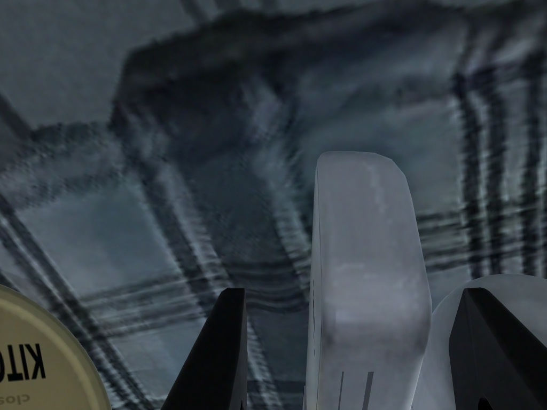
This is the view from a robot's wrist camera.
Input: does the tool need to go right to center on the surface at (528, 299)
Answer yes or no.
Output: Yes
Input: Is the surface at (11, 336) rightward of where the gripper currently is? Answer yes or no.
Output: No
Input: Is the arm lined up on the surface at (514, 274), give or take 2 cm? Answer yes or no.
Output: No
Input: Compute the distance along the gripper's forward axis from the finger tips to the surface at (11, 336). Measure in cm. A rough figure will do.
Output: Around 2 cm
